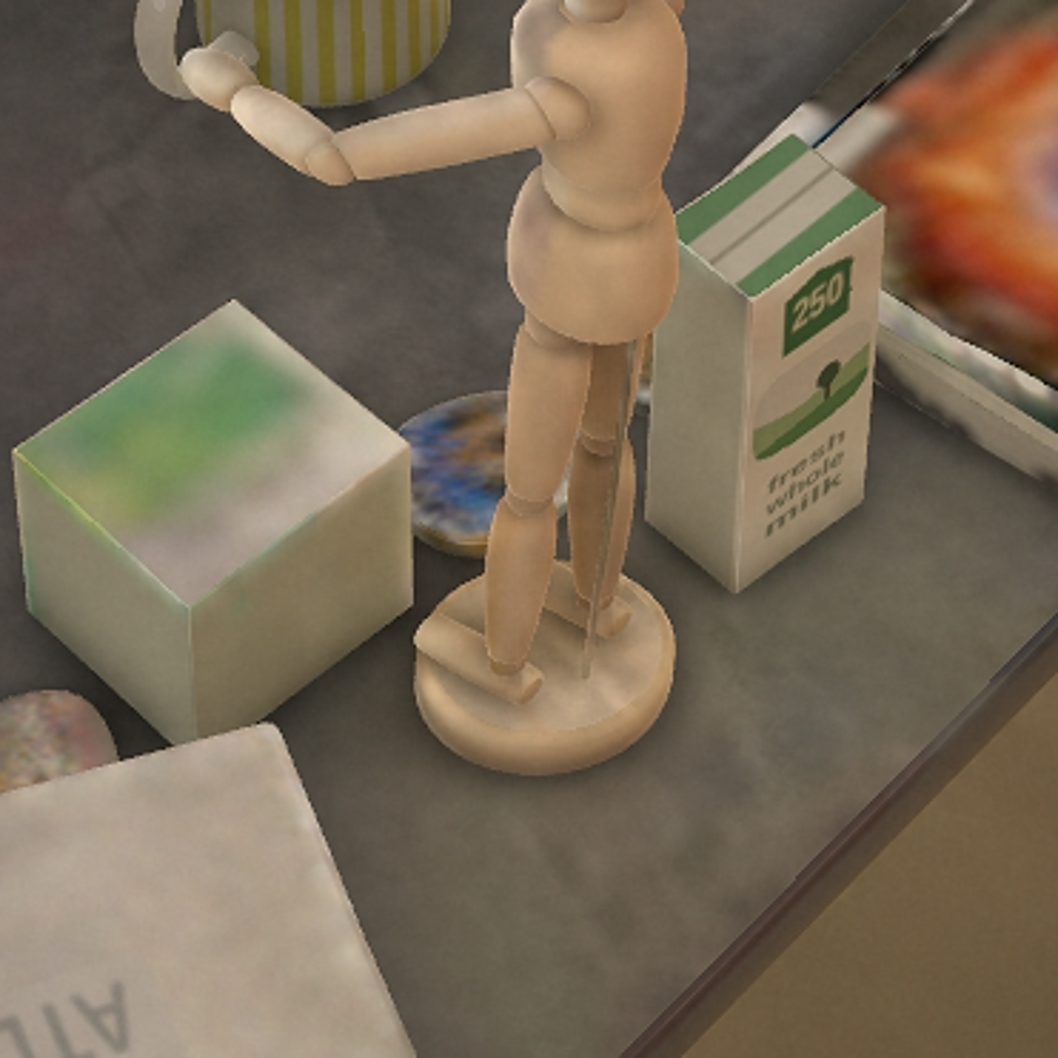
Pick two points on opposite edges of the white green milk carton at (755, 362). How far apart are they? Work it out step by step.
Physical span: about 6.5 cm
Endpoints: (653, 354), (871, 372)
Apparent span = sqrt((871 - 653)^2 + (372 - 354)^2) = 219 px
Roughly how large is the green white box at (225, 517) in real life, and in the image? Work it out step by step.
Physical span: about 11.2 cm
Endpoints: (62, 641), (367, 410)
Apparent span = sqrt((367 - 62)^2 + (641 - 410)^2) = 383 px
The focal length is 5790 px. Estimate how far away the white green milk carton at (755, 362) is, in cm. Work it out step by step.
Depth = focal length * physical span / apparent span = 5790 * 6.5 / 219 = 171.8 cm
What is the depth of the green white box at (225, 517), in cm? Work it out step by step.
Depth = focal length * physical span / apparent span = 5790 * 11.2 / 383 = 169.3 cm
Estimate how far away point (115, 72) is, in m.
1.79
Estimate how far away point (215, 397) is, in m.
1.61
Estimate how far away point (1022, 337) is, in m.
1.66
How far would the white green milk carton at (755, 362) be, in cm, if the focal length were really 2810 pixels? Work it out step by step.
Depth = focal length * physical span / apparent span = 2810 * 6.5 / 219 = 83.4 cm
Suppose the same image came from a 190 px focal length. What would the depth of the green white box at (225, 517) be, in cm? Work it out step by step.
Depth = focal length * physical span / apparent span = 190 * 11.2 / 383 = 5.6 cm
